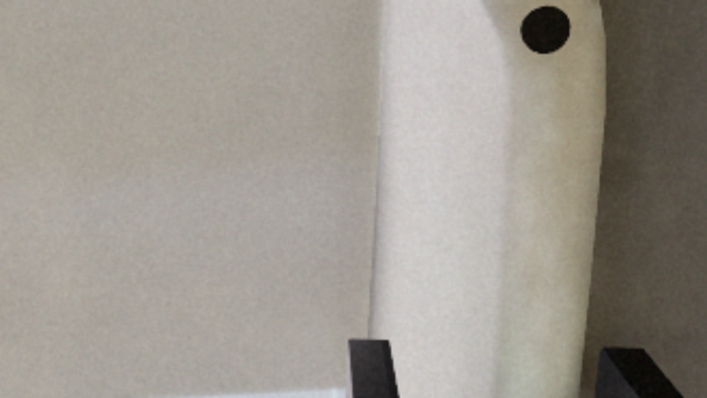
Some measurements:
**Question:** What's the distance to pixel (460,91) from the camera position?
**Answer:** 18.1 cm

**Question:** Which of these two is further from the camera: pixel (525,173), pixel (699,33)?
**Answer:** pixel (699,33)

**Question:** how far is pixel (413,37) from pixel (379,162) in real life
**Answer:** 8.1 cm

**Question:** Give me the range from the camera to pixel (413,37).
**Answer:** 23.9 cm

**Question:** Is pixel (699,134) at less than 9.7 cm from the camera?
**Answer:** no

